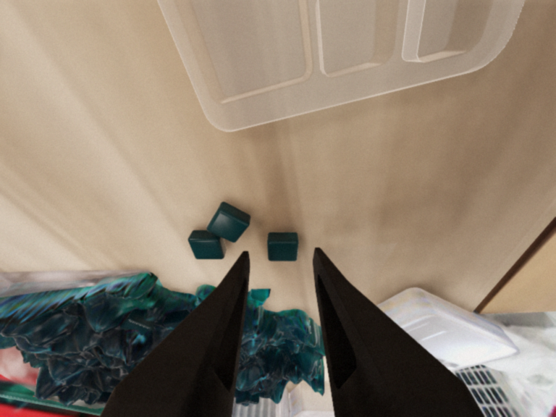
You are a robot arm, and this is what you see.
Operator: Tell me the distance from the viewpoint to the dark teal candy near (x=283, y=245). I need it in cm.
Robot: 11.8 centimeters
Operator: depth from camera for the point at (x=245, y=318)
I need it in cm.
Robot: 16.4 centimeters
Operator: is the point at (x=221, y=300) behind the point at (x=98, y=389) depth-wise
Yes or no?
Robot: no
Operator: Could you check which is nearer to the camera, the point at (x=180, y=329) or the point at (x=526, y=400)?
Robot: the point at (x=180, y=329)
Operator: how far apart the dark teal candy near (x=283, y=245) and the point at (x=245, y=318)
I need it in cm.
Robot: 9.2 centimeters
